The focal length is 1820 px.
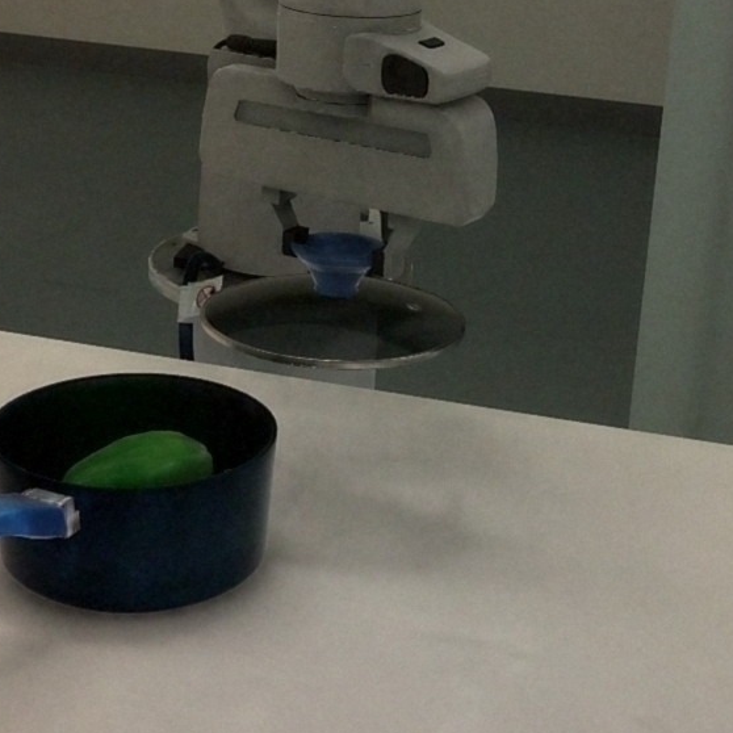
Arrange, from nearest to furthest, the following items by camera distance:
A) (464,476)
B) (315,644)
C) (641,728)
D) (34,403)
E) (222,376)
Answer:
(641,728), (315,644), (34,403), (464,476), (222,376)

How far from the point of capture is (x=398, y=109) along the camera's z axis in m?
1.080

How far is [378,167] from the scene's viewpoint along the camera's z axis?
3.643 feet

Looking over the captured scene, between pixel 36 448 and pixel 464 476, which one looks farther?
pixel 464 476

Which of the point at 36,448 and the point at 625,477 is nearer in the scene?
the point at 36,448

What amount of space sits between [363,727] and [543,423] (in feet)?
1.408

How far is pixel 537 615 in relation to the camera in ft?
3.523

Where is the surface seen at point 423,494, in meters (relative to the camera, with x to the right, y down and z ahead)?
(0.038, 0.086, 1.219)

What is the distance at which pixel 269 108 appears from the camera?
1.142 meters

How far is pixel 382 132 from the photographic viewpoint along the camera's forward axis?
3.625 ft

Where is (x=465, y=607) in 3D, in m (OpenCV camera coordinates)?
(0.059, 0.143, 1.079)

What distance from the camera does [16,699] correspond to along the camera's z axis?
969 mm

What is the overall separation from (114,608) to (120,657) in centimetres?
4.2

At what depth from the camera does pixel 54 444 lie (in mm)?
1158

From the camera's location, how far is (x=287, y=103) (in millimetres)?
1132

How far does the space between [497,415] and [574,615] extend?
0.970ft

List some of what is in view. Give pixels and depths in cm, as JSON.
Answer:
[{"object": "dark blue pot", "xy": [193, 562], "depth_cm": 104.8}]

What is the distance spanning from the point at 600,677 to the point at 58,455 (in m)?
0.377
